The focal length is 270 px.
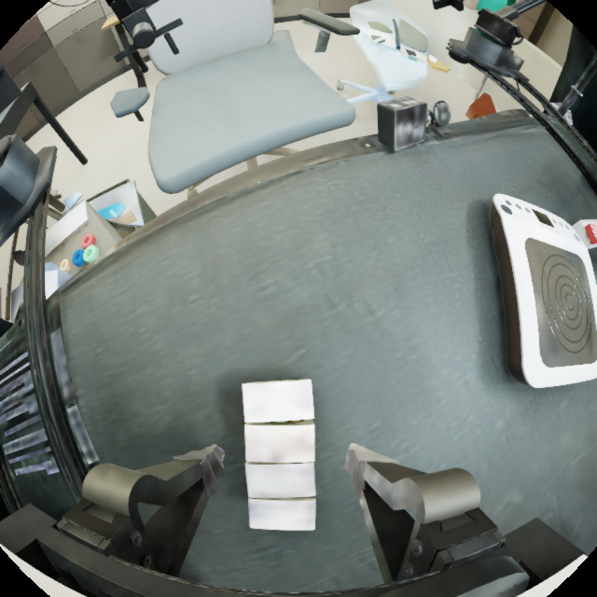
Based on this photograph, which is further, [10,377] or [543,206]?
[543,206]

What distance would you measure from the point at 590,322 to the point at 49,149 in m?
0.70

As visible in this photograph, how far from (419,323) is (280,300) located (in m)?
0.10

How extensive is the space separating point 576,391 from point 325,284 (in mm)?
302

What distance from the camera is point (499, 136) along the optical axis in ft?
0.85

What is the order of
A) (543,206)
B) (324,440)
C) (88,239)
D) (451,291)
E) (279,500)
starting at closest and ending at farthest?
(279,500)
(324,440)
(451,291)
(543,206)
(88,239)

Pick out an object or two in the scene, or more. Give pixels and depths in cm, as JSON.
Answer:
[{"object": "white stove", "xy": [537, 242], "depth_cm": 16.9}, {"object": "white sushi roll", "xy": [274, 403], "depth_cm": 13.4}, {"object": "white sushi slice", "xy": [259, 476], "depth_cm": 12.2}]

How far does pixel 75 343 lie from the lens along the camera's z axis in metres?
0.18

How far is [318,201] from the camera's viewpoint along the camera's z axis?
0.704 feet

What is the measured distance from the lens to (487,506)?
0.454 feet

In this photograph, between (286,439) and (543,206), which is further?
(543,206)

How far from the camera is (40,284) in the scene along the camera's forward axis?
7.39 inches

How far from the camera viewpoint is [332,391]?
172mm

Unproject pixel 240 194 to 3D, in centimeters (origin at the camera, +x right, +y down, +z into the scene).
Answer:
(-5.1, -9.0, 21.7)

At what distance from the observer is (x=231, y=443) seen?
0.16m

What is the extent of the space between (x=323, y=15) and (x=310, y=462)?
47.07 inches

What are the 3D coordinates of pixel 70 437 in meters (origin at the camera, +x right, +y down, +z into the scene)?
(-0.199, 0.121, 0.150)

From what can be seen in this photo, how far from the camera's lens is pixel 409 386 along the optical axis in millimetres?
172
